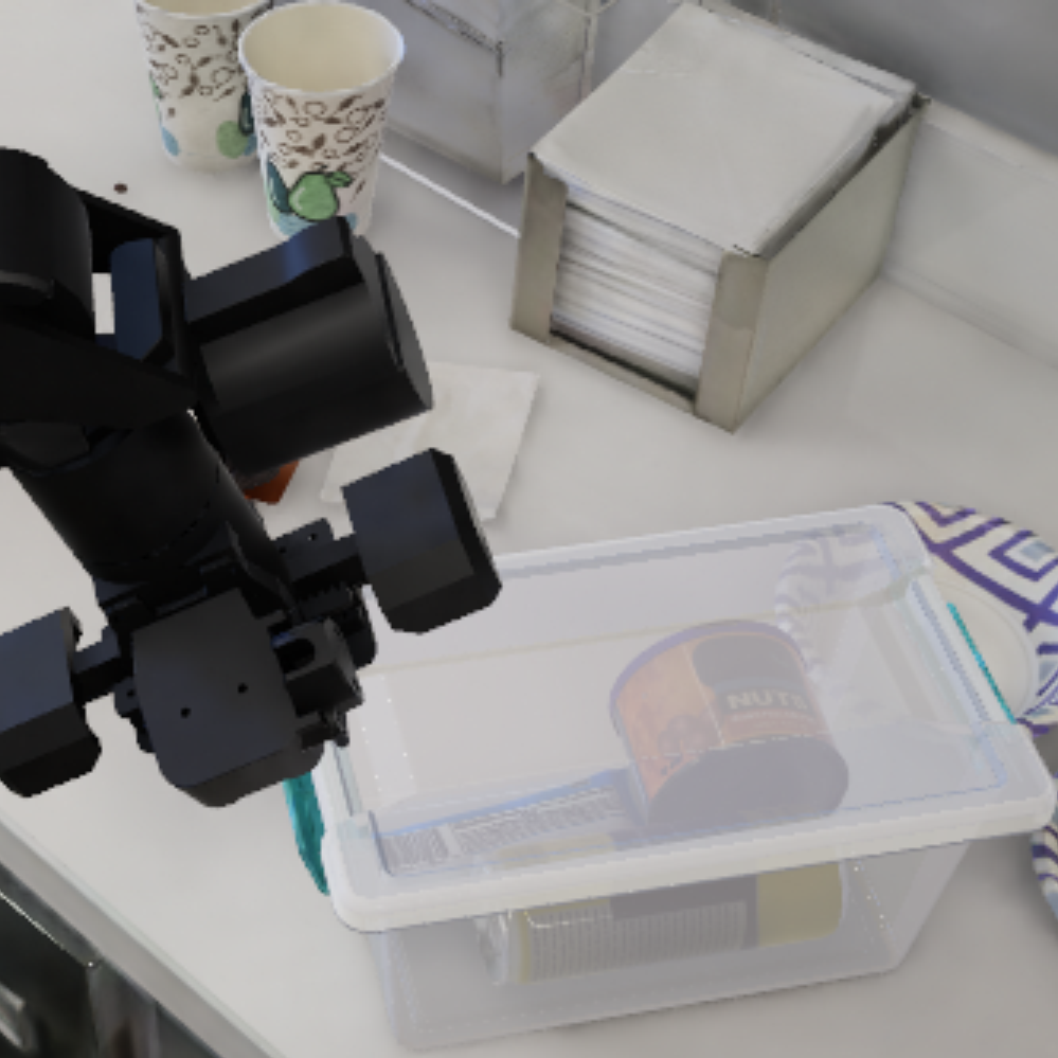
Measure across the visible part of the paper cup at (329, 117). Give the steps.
Actual size ≈ 7.2 cm
Endpoints: (254, 123), (386, 113)
Size in pixels = √((386 - 254)² + (123 - 113)²) = 132 px
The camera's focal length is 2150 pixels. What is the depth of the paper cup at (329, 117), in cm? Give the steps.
Depth = focal length · actual size / size in pixels = 2150 · 7.2 / 132 = 117.3 cm
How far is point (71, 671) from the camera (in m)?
0.745
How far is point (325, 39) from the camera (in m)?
1.195
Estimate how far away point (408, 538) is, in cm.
71.4
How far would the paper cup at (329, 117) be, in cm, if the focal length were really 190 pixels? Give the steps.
Depth = focal length · actual size / size in pixels = 190 · 7.2 / 132 = 10.4 cm
